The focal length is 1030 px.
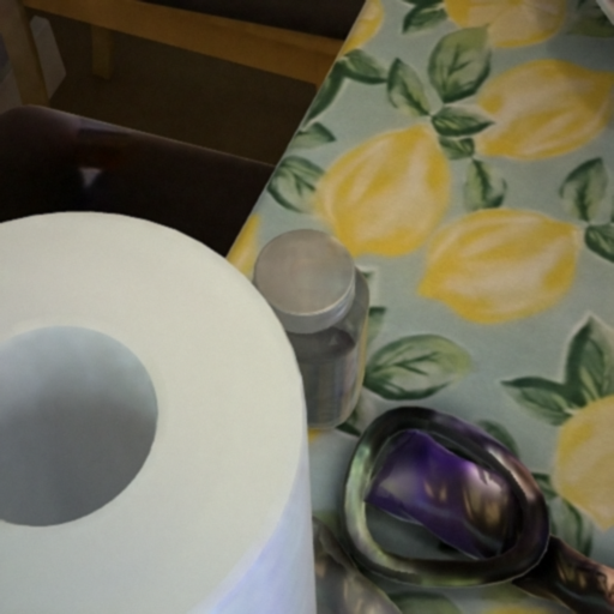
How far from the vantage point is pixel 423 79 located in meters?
0.59

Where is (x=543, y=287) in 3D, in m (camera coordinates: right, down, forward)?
(0.121, -0.010, 0.527)

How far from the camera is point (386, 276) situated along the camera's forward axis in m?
0.53

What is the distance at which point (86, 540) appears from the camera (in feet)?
0.61

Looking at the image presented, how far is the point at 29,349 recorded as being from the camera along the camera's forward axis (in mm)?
212

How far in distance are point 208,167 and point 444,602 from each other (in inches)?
20.56

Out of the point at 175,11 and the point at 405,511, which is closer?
the point at 405,511

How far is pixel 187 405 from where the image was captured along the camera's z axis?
0.20 metres

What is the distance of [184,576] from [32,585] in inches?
1.05

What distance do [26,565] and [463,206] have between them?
0.40 m

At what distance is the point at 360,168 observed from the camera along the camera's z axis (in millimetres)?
565

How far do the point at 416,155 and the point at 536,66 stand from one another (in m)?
0.10

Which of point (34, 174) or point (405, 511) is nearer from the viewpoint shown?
point (405, 511)

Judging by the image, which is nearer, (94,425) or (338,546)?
(94,425)

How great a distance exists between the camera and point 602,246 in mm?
538

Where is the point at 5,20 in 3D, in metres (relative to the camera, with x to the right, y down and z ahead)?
(-0.340, -0.322, 1.164)

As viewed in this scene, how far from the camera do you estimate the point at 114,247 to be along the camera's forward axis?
21.6 cm
